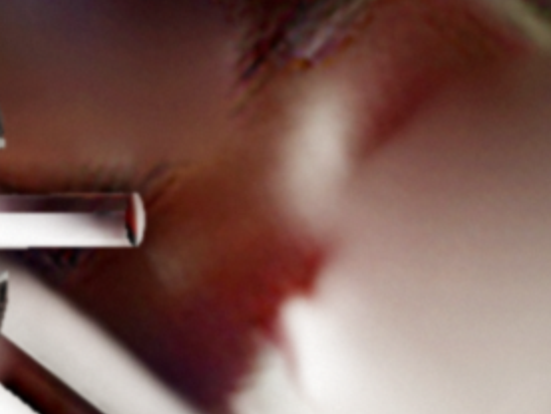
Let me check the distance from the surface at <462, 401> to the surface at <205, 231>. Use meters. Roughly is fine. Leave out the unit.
0.06

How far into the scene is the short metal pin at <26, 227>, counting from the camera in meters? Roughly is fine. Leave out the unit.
0.22

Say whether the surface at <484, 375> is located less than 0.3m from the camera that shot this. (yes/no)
yes

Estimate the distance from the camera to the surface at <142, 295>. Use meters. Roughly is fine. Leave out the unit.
0.23

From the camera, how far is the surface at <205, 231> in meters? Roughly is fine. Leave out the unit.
0.22

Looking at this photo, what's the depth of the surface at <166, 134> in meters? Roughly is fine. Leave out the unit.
0.22

